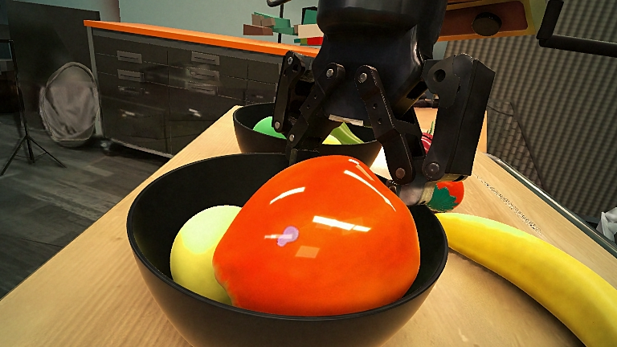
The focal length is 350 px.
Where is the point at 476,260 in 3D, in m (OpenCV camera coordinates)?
(0.133, 0.069, 0.276)

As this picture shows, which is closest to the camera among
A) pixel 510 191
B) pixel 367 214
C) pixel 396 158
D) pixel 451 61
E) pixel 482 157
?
pixel 367 214

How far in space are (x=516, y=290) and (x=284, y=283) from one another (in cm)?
21.3

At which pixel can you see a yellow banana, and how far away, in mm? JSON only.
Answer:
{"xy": [537, 275], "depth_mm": 234}

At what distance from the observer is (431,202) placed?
344 mm

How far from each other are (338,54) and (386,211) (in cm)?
12.5

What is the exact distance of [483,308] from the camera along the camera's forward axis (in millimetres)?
233

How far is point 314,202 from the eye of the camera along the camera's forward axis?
0.427 ft

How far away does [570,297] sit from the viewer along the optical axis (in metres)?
0.21

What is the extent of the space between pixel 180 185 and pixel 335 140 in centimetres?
17.4

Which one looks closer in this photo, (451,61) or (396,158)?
(451,61)

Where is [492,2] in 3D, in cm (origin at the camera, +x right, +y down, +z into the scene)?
(11.7, -10.8, 22.0)

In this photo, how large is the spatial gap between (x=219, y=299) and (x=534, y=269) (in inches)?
8.15

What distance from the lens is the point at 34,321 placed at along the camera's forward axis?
0.18 m

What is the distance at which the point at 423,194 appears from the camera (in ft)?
0.60

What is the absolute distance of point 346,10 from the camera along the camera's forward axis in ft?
0.59

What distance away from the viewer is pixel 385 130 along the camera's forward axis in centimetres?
18.4

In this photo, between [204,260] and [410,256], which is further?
[204,260]
